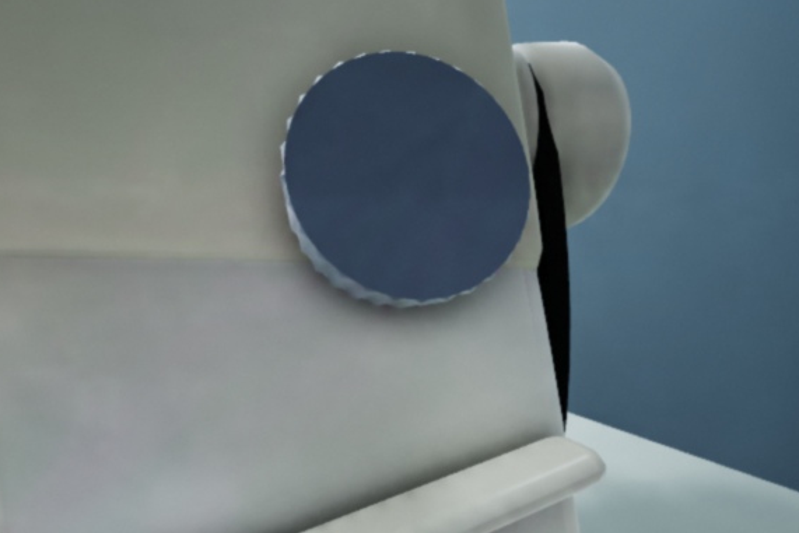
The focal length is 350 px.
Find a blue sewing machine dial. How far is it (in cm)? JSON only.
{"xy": [441, 221], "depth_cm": 6.8}
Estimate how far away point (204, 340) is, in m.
0.072
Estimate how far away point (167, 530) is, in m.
0.067
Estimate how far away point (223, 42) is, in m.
0.079
